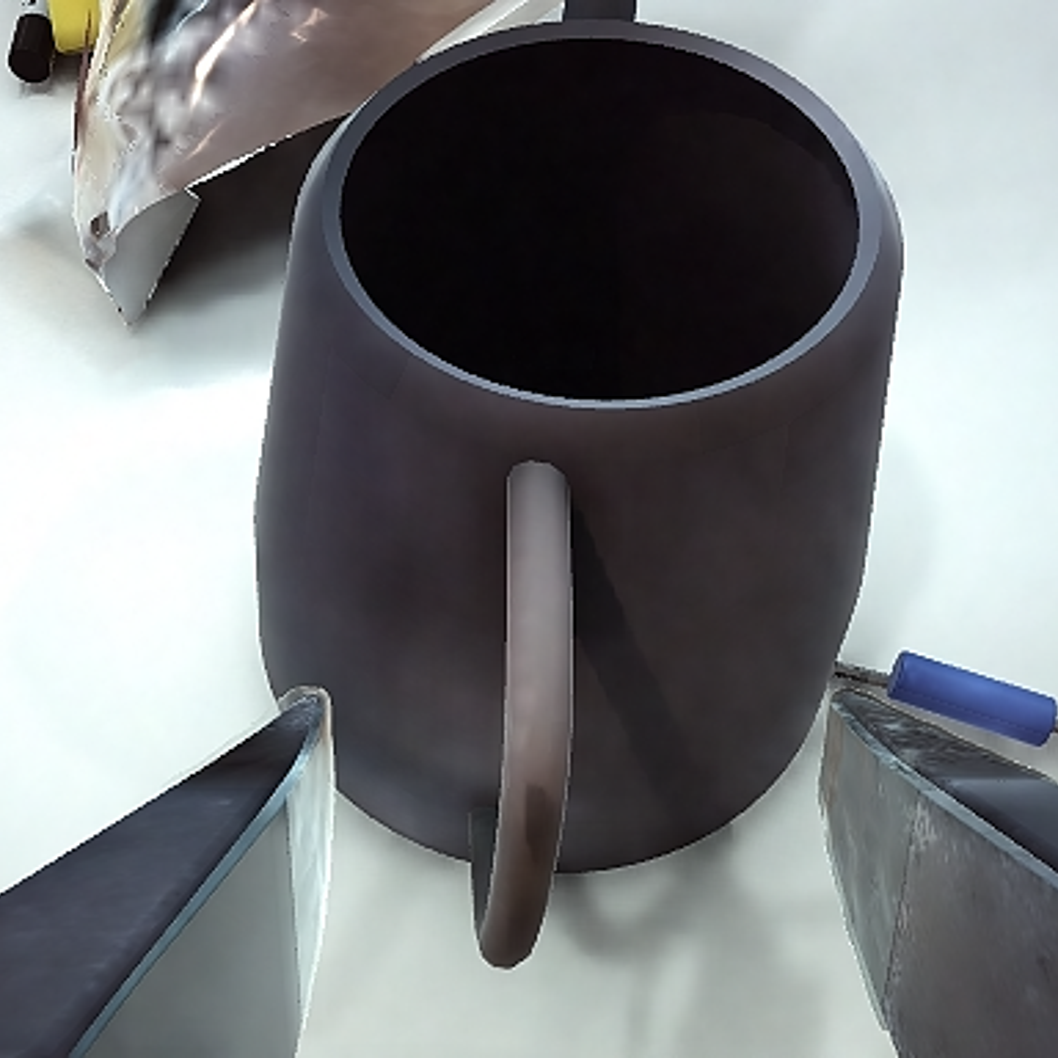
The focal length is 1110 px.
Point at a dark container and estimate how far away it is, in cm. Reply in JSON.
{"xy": [494, 574], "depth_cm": 20.0}
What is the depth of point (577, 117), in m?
0.24
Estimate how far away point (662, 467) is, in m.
0.18
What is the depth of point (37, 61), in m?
0.45
